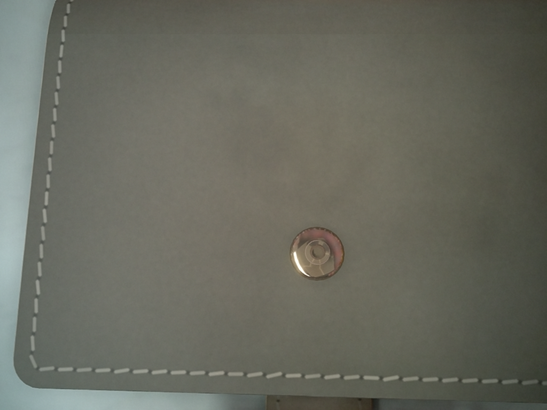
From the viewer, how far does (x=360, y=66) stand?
0.320ft

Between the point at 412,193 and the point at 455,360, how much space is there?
29 mm

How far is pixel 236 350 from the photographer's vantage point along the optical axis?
0.090 meters

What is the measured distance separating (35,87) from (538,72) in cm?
10.4

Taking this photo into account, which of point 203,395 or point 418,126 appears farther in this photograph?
point 203,395

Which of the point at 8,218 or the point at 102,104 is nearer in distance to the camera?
the point at 102,104

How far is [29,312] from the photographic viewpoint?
0.302 ft

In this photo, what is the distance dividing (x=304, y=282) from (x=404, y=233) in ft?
0.063

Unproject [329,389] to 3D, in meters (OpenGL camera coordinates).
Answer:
(0.009, -0.031, -0.088)

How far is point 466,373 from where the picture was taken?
0.088 meters

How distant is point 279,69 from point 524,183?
0.158ft

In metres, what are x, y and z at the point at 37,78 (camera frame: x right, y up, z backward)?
(-0.053, 0.028, -0.119)

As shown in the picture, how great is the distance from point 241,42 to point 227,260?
0.134 ft

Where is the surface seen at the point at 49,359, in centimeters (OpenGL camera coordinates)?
(-3.8, -2.6, -9.1)

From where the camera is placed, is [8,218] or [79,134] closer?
[79,134]

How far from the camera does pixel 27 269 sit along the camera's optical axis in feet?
0.306

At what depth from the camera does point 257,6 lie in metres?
0.102

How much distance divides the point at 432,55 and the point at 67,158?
7.0 cm

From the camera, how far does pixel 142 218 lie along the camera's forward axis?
9.4 centimetres

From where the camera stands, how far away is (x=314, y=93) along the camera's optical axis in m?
0.097

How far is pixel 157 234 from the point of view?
9.3 centimetres
